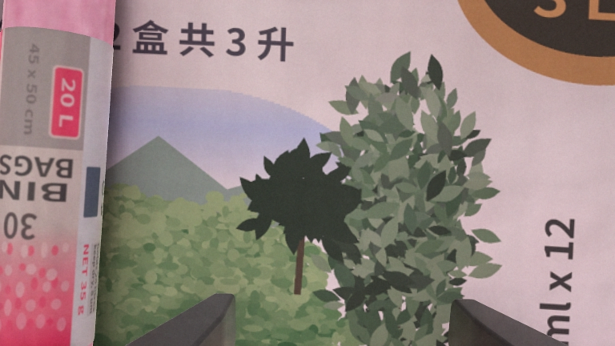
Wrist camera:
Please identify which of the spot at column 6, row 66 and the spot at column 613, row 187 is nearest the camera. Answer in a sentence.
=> The spot at column 6, row 66 sits closer.
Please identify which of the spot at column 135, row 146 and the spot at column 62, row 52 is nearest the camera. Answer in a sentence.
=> The spot at column 62, row 52 sits closer.
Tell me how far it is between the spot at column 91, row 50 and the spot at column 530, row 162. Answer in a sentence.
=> My estimate is 12.4 cm.
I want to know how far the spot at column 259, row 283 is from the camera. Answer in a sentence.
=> The depth is 15.1 cm.
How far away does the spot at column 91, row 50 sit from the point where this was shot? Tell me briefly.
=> Looks like 13.3 cm.
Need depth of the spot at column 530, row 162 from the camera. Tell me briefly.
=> Looks like 15.0 cm.
